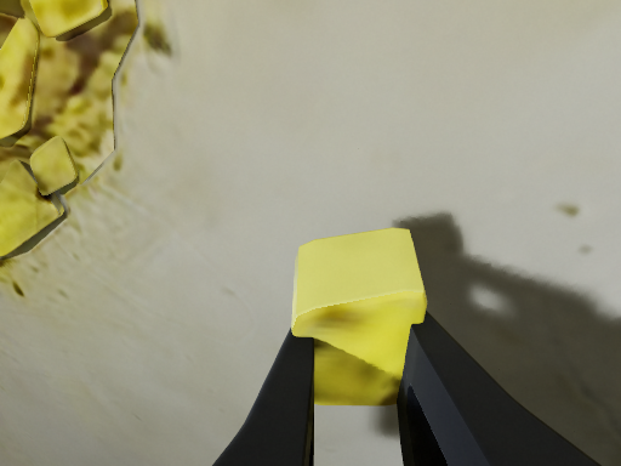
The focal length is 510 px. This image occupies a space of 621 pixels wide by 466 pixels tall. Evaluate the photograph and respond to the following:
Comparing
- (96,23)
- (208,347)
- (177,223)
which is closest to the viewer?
(96,23)

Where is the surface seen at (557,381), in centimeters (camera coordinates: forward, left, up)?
(21.2, -10.2, -6.2)

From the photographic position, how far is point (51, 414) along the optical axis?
1.425 feet

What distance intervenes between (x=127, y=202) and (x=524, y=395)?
20.0cm

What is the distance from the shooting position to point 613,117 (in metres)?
0.15

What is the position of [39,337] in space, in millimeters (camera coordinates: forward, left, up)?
(358, 190, -73)

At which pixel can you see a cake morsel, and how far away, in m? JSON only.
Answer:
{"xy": [371, 293], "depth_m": 0.078}

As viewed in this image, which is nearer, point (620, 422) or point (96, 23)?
point (96, 23)

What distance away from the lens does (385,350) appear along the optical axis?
84mm

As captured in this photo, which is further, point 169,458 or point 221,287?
point 169,458

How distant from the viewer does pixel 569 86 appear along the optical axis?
0.14m

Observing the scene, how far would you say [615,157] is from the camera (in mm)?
152

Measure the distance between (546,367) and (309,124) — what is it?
137 mm

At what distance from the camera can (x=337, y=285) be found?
3.19 inches

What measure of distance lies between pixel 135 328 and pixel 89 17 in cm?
18.6

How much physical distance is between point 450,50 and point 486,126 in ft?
0.09

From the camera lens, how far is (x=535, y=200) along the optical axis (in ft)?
0.56

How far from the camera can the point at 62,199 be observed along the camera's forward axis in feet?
0.85
